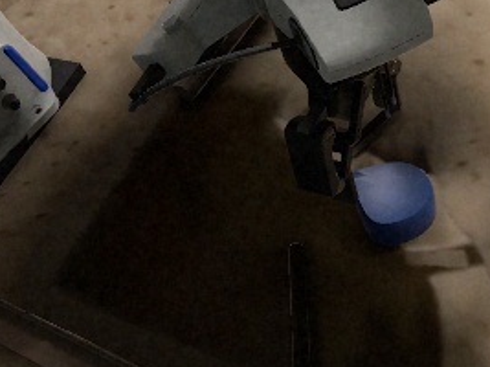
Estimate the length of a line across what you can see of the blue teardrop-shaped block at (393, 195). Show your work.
Physical size ≈ 6.5 cm
Endpoints: (387, 163), (403, 243)
Size in pixels = √((403 − 387)² + (243 − 163)²) = 82 px
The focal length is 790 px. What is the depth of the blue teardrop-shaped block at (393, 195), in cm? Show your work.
Distance = focal length × physical size / size in pixels = 790 × 6.5 / 82 = 62.6 cm
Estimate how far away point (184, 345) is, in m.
0.608
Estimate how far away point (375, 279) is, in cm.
59.6
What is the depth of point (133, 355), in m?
0.616
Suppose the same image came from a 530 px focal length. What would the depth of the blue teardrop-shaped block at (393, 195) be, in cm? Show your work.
Distance = focal length × physical size / size in pixels = 530 × 6.5 / 82 = 42.0 cm
